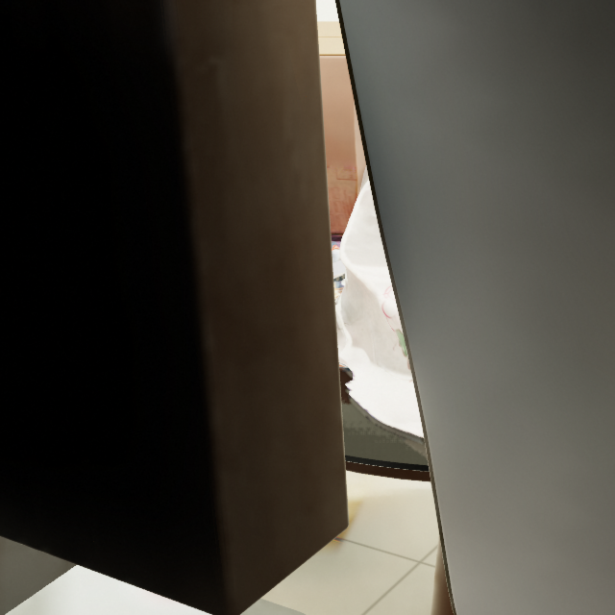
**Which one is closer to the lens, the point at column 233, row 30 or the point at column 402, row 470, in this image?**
The point at column 233, row 30.

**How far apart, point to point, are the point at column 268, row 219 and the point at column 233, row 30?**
Roughly 0.2 m.

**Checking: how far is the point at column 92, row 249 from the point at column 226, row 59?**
Roughly 0.2 m.

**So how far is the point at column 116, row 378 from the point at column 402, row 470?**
Roughly 0.6 m.

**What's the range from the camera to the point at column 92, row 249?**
Roughly 1.4 m.

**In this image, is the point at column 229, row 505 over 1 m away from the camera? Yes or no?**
Yes.

